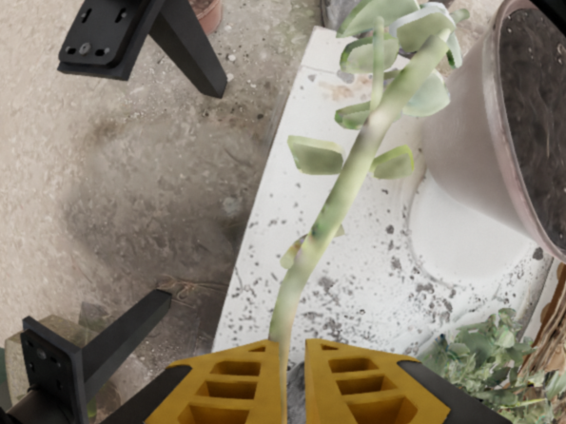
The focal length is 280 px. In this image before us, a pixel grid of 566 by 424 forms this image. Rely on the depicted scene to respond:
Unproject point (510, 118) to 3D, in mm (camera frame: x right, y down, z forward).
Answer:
(96, -40, 89)

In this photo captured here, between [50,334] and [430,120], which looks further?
[50,334]

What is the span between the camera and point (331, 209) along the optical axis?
7.7 centimetres

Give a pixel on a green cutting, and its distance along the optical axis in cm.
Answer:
(415, 80), 6.6 cm

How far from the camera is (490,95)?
8.8 centimetres

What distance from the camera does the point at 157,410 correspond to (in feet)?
0.113

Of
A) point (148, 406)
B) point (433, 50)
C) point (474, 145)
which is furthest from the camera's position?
point (474, 145)

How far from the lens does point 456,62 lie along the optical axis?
0.078 meters

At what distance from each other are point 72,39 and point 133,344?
436 millimetres

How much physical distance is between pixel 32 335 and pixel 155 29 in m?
0.350

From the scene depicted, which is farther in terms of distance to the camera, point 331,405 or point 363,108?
point 363,108

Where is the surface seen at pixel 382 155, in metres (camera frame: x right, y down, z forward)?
(0.030, -0.017, 0.080)

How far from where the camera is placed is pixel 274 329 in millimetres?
79

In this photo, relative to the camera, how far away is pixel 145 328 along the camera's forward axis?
43.4cm

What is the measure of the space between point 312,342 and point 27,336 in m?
0.301

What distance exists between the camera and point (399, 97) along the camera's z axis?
69mm

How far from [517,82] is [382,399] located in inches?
5.24

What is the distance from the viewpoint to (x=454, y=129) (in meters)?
0.134
